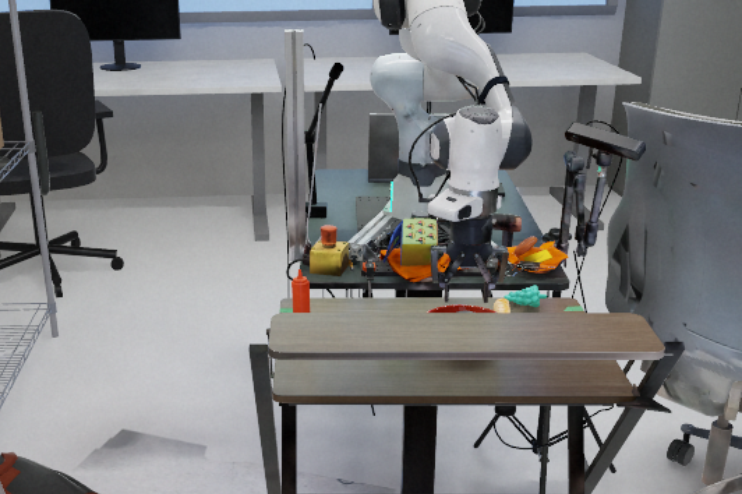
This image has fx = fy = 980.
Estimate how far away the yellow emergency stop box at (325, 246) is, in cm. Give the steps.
True size ≈ 10.9 cm
Endpoints: (325, 226), (325, 274)
Size in pixels = 274 - 226 = 48 px
Depth = focal length * true size / size in pixels = 980 * 10.9 / 48 = 222.5 cm
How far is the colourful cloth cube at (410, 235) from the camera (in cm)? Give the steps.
True size ≈ 10.5 cm
Endpoints: (410, 219), (410, 266)
Size in pixels = 266 - 219 = 47 px
Depth = focal length * true size / size in pixels = 980 * 10.5 / 47 = 218.9 cm
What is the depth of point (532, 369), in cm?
176.6
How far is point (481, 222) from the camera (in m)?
1.721
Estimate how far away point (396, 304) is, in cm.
204.9
